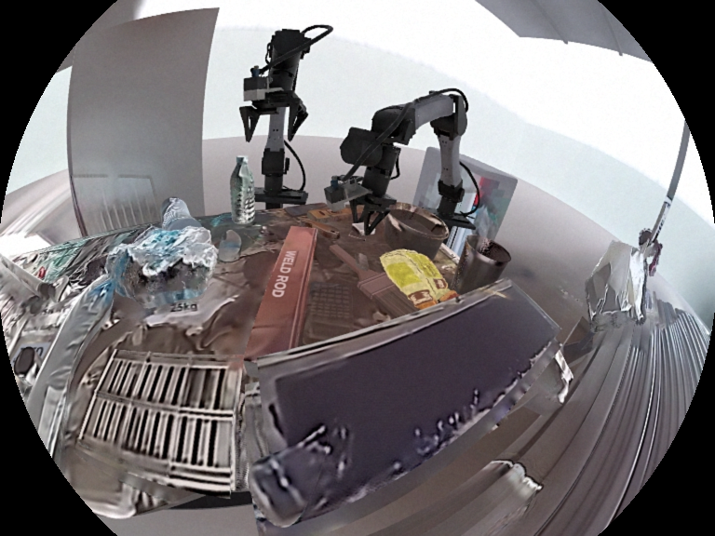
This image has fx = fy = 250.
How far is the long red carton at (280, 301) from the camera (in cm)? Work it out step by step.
True span ≈ 6.5 cm
Edges: (263, 295), (303, 309)
Span in the image = √((303 − 263)² + (309 − 295)²) = 42 px
Depth = focal length × true span ÷ span in the image = 250 × 6.5 ÷ 42 = 38.7 cm
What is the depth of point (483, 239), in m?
0.497
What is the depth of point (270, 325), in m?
0.316
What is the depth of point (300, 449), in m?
0.161
